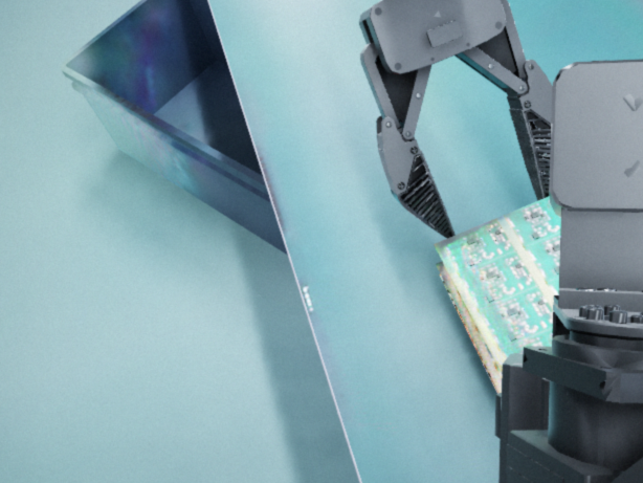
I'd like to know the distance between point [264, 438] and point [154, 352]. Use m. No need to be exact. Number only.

0.3

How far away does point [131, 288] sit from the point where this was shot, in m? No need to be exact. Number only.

1.6

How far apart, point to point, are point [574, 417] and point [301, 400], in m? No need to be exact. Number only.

1.2

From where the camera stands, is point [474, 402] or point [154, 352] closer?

point [474, 402]

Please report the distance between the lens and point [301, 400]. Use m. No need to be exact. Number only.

1.3

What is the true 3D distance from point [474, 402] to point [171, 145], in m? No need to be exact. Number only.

1.2

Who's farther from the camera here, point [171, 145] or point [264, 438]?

point [171, 145]

